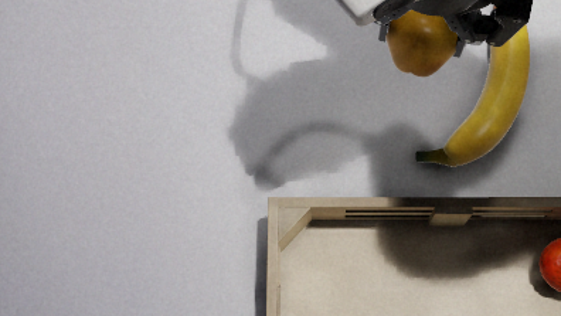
Query: From this vantage point, how far off is the yellow banana at (488, 125), in centimetres? Number only.
Result: 71.2
Query: Between the spot at pixel (520, 81) and the yellow banana at (488, 125), what's the distance, in centimetres? Number only.
Result: 5.3
Query: The spot at pixel (129, 41) — depth, in centimetres? Number only.
Result: 79.1
Query: What's the depth to the spot at pixel (431, 140), in centimetres? Number only.
Result: 74.8
Query: What is the direct line distance between the spot at pixel (105, 173) and the spot at pixel (431, 140), in centimetres? Number only.
Result: 29.8
Query: Need depth of the spot at pixel (279, 125) from the camera. Use centimetres. Number only.
Result: 75.9
Query: Please tell me the depth of the spot at pixel (556, 286) as seen from the camera. Use centimetres. Number only.
Result: 67.5
